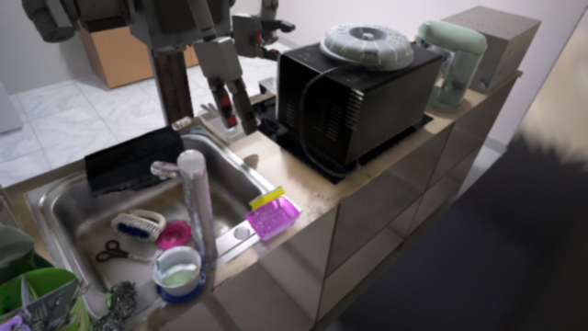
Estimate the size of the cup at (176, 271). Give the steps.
Physical size ≈ 10.2 cm
Edges: (176, 246), (176, 295)
Size in pixels = 295 − 246 = 49 px
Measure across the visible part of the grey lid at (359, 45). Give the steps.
Physical size ≈ 28.6 cm
Edges: (321, 40), (413, 53)
Size in pixels = √((413 − 321)² + (53 − 40)²) = 93 px
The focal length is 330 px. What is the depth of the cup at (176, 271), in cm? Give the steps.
Distance = focal length × physical size / size in pixels = 330 × 10.2 / 49 = 68.7 cm
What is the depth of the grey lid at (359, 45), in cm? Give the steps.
Distance = focal length × physical size / size in pixels = 330 × 28.6 / 93 = 101.5 cm
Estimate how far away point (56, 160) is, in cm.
238.9
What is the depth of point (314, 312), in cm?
143.1
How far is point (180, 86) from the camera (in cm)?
159.8
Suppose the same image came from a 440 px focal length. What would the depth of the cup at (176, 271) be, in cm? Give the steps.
Distance = focal length × physical size / size in pixels = 440 × 10.2 / 49 = 91.6 cm
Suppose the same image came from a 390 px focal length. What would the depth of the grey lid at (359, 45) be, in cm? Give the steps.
Distance = focal length × physical size / size in pixels = 390 × 28.6 / 93 = 119.9 cm
